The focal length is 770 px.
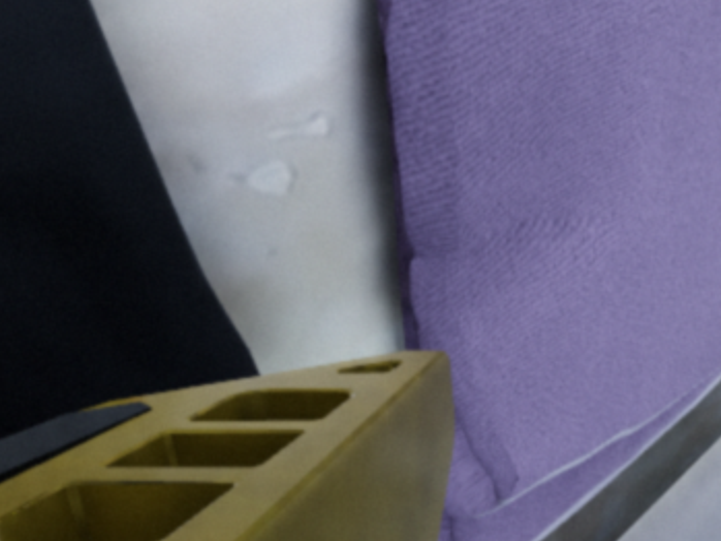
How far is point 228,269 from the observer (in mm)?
147

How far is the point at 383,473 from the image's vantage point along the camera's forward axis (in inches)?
2.75

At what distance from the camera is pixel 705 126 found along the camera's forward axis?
0.180m

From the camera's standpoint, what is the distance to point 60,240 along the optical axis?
116 mm

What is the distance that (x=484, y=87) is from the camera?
0.143 m

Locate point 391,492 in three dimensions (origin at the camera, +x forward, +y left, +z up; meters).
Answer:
(0.072, -0.004, -0.020)

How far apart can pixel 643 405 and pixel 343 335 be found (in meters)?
0.093

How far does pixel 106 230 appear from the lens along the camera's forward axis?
0.116 m

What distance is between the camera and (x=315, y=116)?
0.470 feet

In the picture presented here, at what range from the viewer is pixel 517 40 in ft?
0.466

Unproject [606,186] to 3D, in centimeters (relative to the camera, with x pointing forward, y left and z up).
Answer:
(16.6, -5.6, 1.9)

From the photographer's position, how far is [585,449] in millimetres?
197

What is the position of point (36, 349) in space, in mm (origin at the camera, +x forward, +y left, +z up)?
(119, 39, -10)
